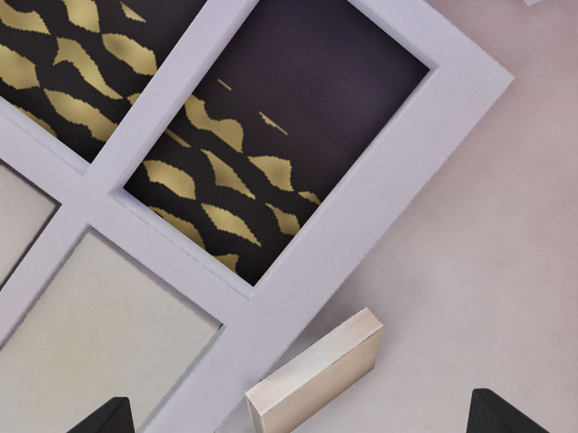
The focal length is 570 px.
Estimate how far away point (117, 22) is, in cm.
17.8
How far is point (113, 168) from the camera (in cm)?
17.4
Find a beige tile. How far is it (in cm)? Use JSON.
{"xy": [286, 393], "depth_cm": 18.3}
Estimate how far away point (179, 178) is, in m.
0.187
